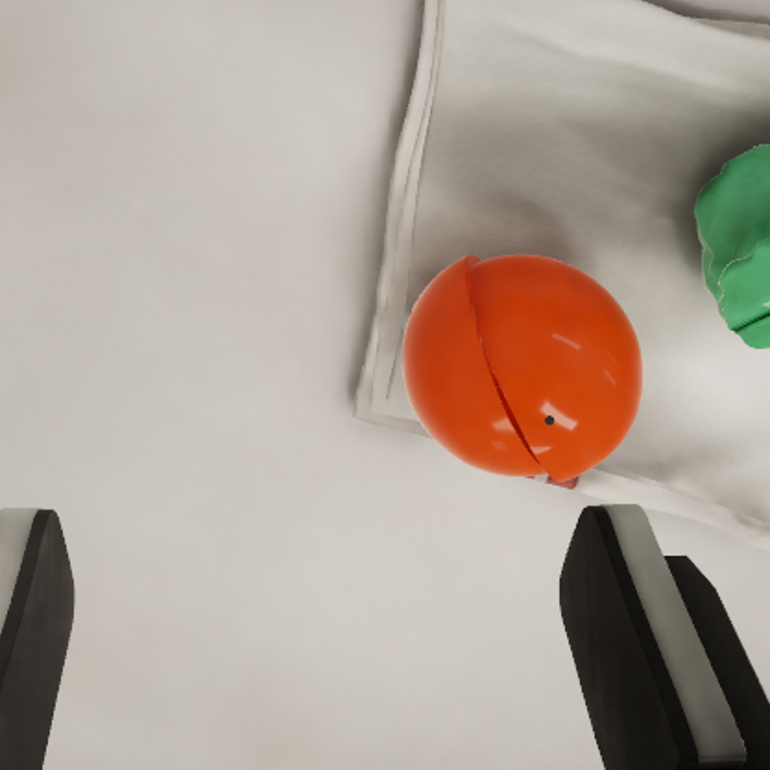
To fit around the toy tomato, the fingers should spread 5.7 centimeters.
